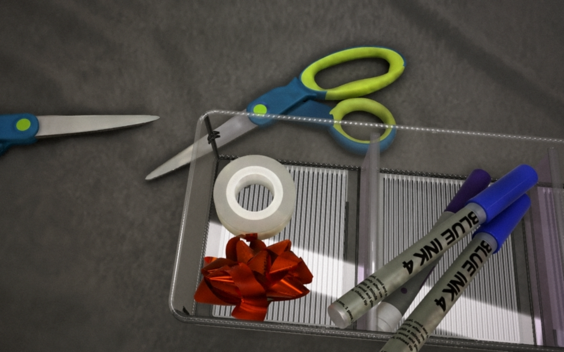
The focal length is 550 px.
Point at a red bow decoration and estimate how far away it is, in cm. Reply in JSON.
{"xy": [284, 277], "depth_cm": 31.3}
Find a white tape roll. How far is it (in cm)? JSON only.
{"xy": [224, 191], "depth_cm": 35.2}
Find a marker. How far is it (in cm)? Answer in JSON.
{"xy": [450, 292], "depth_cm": 29.4}
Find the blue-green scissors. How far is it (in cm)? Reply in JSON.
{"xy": [303, 87], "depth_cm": 39.8}
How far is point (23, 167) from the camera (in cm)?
38.1
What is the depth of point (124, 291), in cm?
34.6
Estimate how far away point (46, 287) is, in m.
0.350
